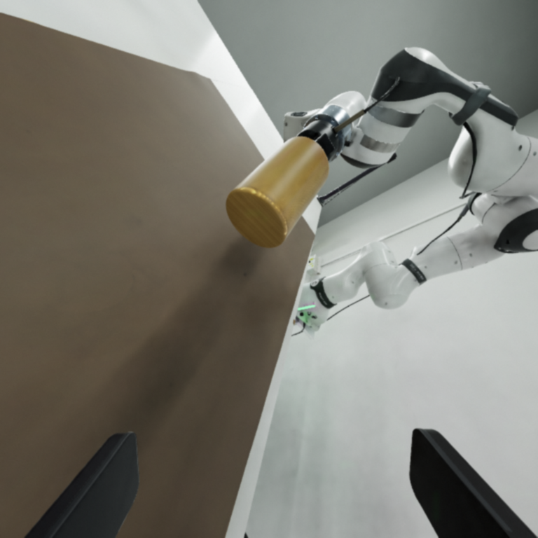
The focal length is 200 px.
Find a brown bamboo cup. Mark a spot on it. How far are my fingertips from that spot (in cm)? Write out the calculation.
Where the fingertips would meet: pixel (273, 420), depth ≈ 7.6 cm
Brown bamboo cup: pixel (264, 202), depth ≈ 19.6 cm
Forward = object depth − fingertip depth = 19.6 − 7.6 = 12.0 cm
Right of the fingertips ≈ -0.6 cm
Down from the fingertips ≈ -12.3 cm
Distance = √(forward² + right² + down²) = √(12.0² + (-0.6)² + (-12.3)²) = 17.2 cm
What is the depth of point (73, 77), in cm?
37.2
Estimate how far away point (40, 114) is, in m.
0.31
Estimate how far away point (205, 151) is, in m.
0.60
